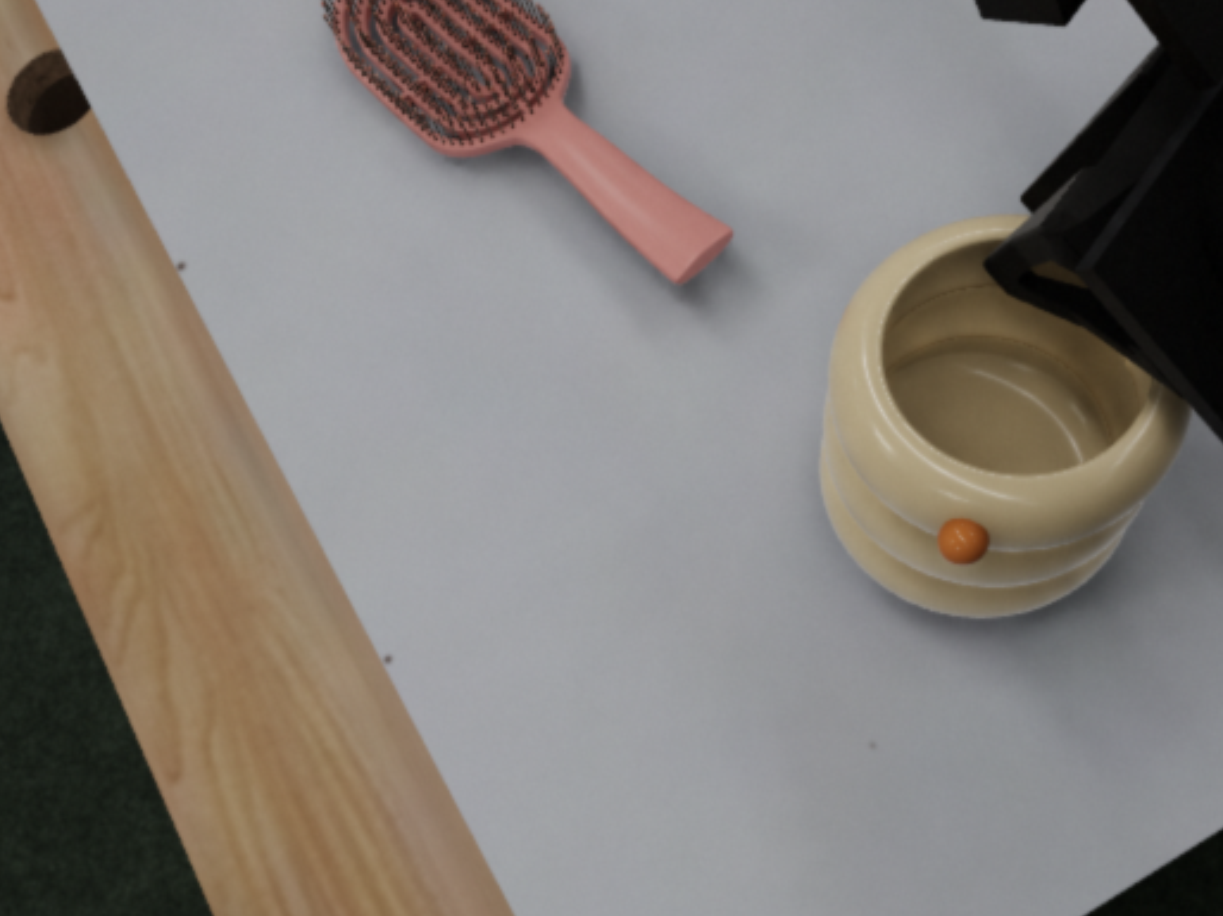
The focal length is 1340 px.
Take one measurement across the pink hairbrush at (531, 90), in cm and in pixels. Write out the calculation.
True size ≈ 5.9 cm
Opposite edges: (471, 156), (568, 51)
Size in the image = √((568 - 471)² + (156 - 51)²) = 143 px
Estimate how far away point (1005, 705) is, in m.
0.45
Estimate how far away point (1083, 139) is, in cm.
36.7
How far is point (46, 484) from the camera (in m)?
0.57
